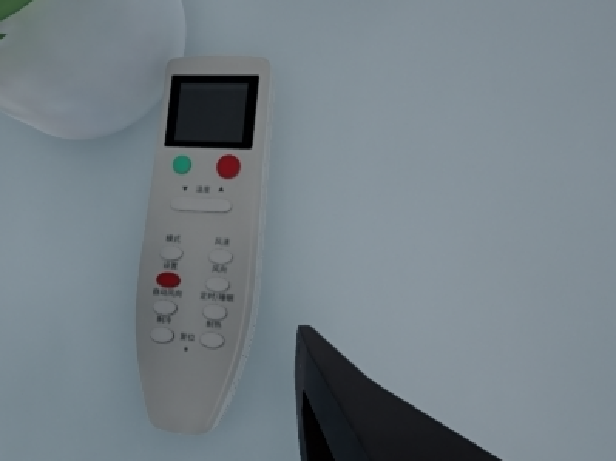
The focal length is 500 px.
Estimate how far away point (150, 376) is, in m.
0.167
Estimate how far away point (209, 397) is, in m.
0.163
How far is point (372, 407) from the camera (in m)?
0.066
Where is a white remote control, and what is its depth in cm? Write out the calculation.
Location: (176, 267)
Endpoints: (182, 434), (222, 53)
Apparent size = sqrt((222 - 182)^2 + (434 - 53)^2) = 383 px
Real size ≈ 12.9 cm
Distance = focal length * real size / apparent size = 500 * 12.9 / 383 = 16.8 cm
